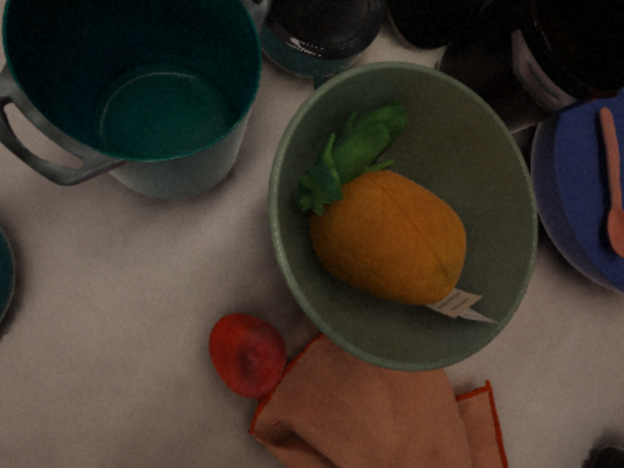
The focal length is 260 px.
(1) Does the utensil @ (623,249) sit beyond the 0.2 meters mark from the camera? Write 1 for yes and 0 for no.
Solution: 1
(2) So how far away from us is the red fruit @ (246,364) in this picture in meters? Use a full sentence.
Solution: In camera coordinates, the red fruit @ (246,364) has a depth of 0.142 meters.
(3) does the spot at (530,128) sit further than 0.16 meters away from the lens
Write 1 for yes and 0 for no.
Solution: 1
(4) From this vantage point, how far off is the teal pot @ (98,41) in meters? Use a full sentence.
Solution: From the viewpoint of this photo, the teal pot @ (98,41) is 0.144 meters away.
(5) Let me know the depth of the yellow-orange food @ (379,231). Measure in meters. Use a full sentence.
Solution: The camera's distance to the yellow-orange food @ (379,231) comes out to 0.154 meters.
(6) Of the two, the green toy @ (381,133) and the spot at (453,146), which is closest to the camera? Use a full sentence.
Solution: Measured from the camera, the closer of the green toy @ (381,133) and the spot at (453,146) is the green toy @ (381,133).
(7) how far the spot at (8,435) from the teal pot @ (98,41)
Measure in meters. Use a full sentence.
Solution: A string stretched from the spot at (8,435) to the teal pot @ (98,41) would measure 0.257 meters.
